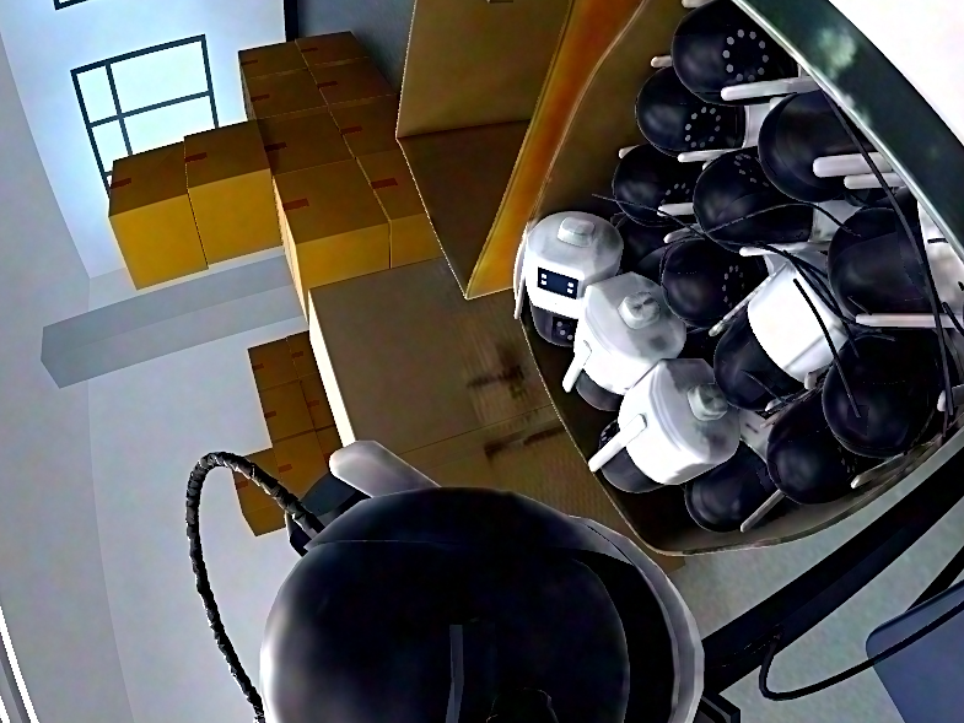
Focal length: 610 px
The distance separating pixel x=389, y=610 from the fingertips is 39 mm.
